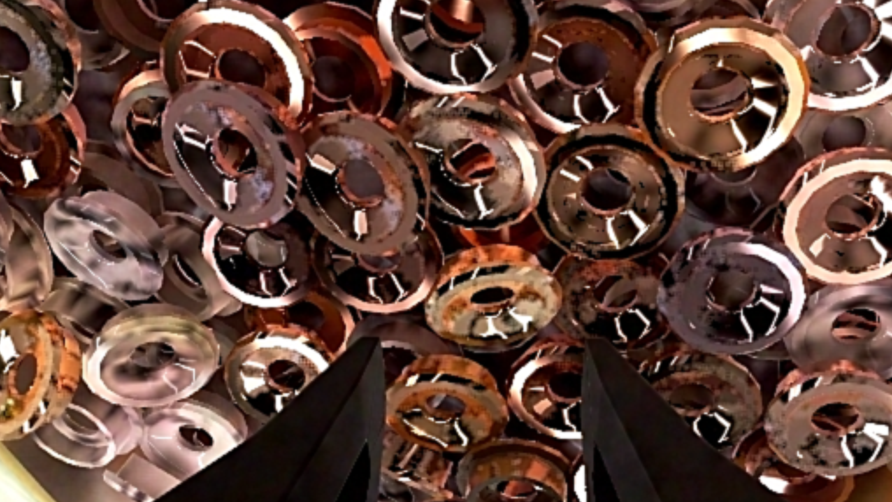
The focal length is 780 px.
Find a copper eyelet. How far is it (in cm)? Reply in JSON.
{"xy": [474, 267], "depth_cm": 11.2}
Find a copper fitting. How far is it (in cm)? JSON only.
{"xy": [244, 204], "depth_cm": 10.5}
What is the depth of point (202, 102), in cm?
9.9
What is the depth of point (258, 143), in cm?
10.0
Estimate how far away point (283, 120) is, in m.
0.10
